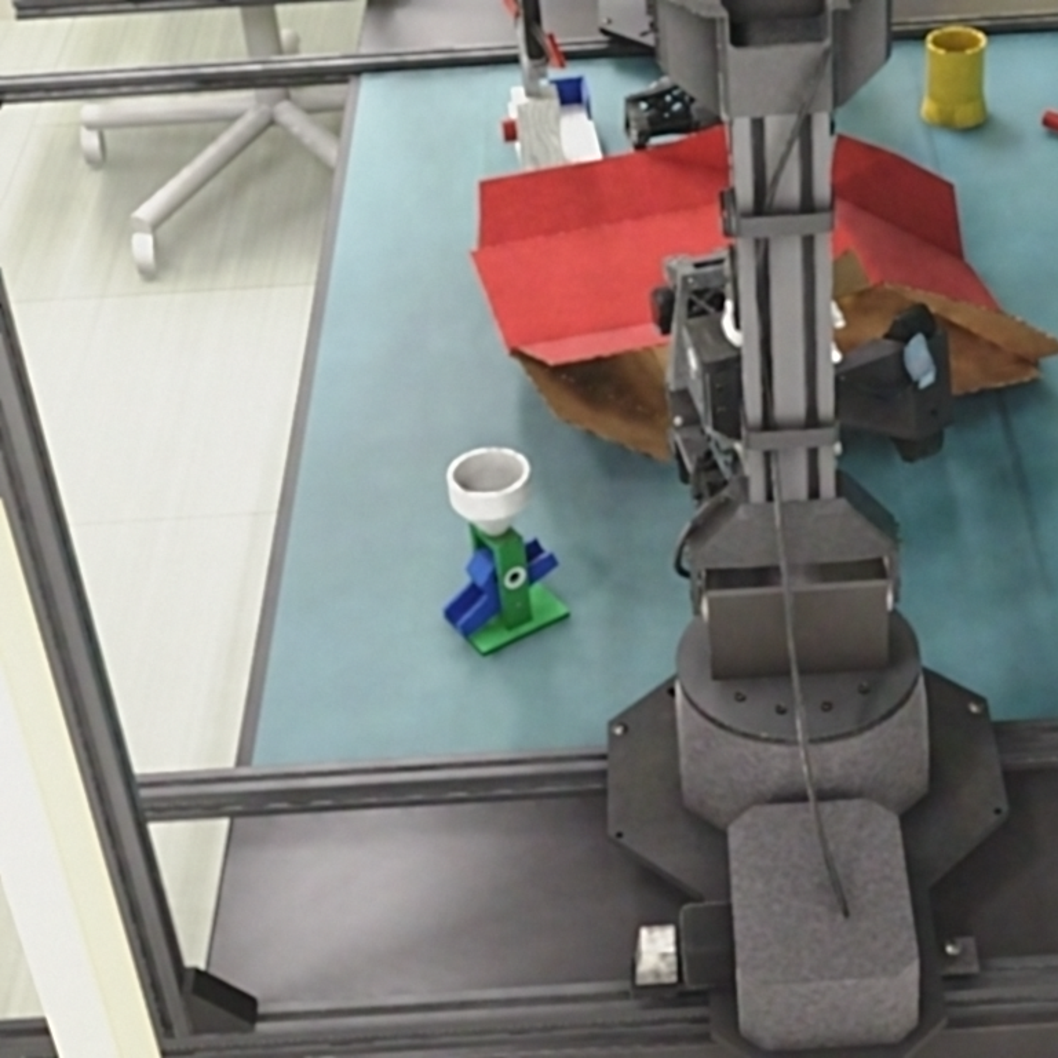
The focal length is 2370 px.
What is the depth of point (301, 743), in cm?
131.7
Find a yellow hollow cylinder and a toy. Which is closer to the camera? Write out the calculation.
Yellow hollow cylinder: at (958, 72), depth ≈ 181.9 cm
Toy: at (498, 605), depth ≈ 137.1 cm
Depths: 137.1 < 181.9
Closer to the camera: toy
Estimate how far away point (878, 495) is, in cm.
147.4
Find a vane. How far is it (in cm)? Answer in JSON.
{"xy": [533, 30], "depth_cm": 160.9}
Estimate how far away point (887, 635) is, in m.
1.165
